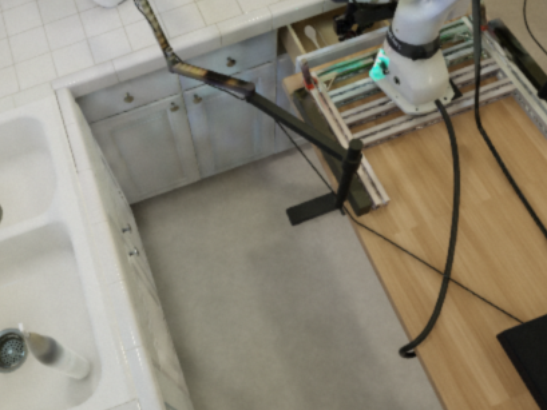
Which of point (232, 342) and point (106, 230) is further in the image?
point (232, 342)

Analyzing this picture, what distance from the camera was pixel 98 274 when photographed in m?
1.27

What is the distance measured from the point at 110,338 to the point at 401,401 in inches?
48.46

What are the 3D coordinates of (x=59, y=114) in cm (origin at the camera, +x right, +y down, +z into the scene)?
(-57.9, -24.7, 144.8)

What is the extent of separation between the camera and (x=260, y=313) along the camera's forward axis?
2.18m

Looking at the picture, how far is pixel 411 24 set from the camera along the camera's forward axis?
1333 millimetres

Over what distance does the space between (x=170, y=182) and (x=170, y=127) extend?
1.249 ft

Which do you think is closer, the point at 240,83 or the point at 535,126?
the point at 240,83

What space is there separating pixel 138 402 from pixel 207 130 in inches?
42.84

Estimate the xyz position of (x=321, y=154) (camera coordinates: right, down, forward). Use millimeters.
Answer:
(117, -132, 1476)

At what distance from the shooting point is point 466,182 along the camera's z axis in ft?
4.75

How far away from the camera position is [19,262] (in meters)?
1.44

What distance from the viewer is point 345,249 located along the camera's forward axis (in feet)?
7.54

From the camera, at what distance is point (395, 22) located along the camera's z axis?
1.38 metres

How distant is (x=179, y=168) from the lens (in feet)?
7.09

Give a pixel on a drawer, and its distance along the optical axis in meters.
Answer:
[260, 43], 1.692 meters

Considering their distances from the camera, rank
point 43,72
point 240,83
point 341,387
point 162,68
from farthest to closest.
point 341,387, point 162,68, point 43,72, point 240,83

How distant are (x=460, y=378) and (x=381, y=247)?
314 mm
